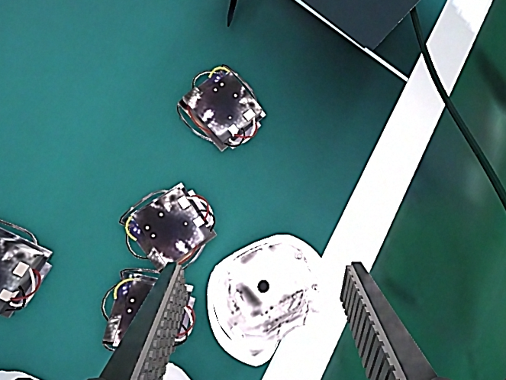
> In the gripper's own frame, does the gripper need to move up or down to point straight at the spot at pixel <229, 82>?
Up
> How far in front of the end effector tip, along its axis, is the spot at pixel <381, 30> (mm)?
150 millimetres
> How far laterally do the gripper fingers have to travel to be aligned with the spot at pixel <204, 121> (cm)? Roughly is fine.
Left: 4 centimetres
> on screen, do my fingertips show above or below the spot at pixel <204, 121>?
Below
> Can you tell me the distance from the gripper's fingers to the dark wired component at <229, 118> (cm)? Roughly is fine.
13 centimetres
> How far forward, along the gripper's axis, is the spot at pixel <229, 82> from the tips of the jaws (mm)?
124 millimetres
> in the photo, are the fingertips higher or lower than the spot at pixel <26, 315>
Higher
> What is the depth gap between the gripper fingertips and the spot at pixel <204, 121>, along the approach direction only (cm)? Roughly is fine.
10 centimetres
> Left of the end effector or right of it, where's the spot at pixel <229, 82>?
Left
